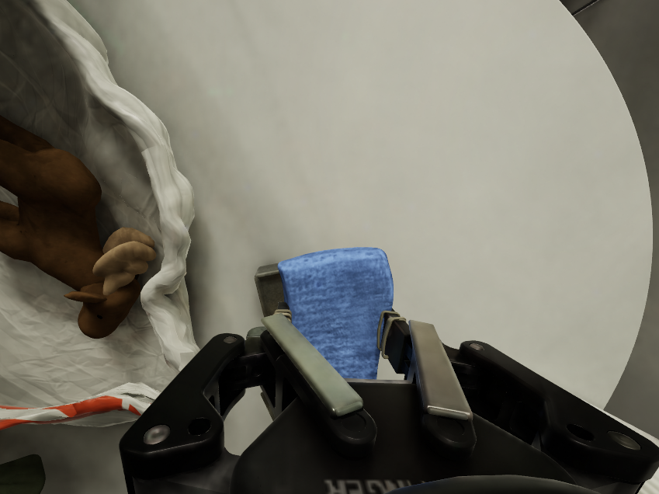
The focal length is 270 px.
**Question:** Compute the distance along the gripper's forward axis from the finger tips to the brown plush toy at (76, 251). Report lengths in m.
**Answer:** 0.095 m

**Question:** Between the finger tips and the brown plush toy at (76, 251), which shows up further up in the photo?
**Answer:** the brown plush toy at (76, 251)

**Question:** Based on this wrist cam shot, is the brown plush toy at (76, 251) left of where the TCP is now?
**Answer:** yes

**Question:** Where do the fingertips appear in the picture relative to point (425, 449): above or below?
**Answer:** above

